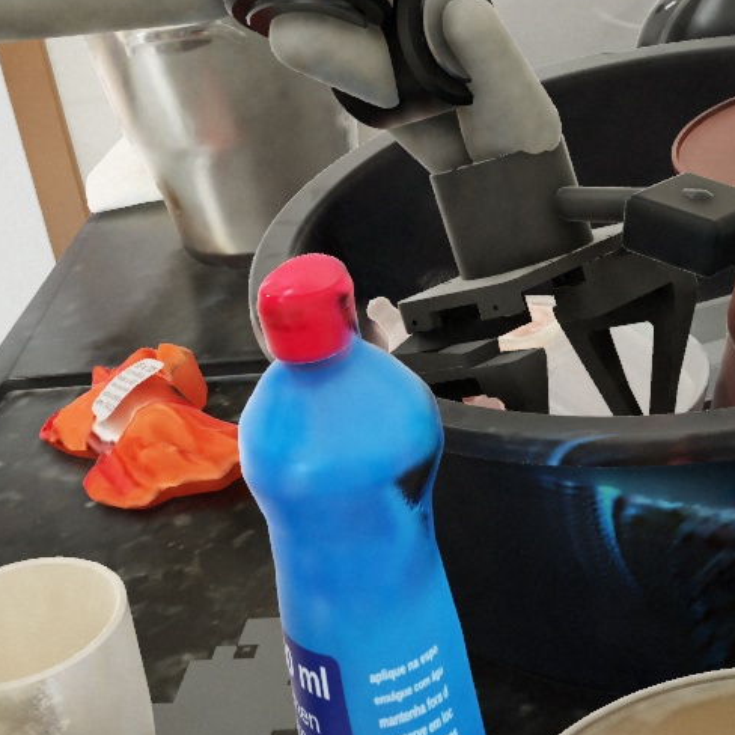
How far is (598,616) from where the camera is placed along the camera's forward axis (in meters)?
0.770

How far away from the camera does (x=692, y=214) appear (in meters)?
0.723

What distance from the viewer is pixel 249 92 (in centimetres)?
113.6

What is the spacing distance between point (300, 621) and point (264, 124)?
55.9 cm

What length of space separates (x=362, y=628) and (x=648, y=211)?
0.672 ft

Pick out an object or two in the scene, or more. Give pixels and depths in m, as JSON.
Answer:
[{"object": "orange cloth", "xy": [115, 419], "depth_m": 1.051}, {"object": "blue cleaner bottle", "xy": [371, 506], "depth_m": 0.611}]

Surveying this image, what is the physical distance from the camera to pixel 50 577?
31.06 inches

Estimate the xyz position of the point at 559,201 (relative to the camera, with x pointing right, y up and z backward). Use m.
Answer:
(0.076, 0.066, -0.779)

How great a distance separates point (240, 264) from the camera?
1208 mm

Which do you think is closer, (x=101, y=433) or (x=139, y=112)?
(x=101, y=433)

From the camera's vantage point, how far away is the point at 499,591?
79.2 cm

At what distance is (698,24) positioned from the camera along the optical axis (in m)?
1.033

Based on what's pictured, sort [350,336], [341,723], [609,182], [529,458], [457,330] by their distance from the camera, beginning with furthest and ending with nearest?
[609,182], [457,330], [529,458], [341,723], [350,336]

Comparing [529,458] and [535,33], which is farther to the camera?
[535,33]

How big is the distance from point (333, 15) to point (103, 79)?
1.541ft

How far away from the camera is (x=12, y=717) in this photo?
28.43 inches

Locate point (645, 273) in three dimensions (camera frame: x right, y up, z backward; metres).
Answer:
(0.114, 0.039, -0.809)

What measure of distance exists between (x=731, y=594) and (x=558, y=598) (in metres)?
0.068
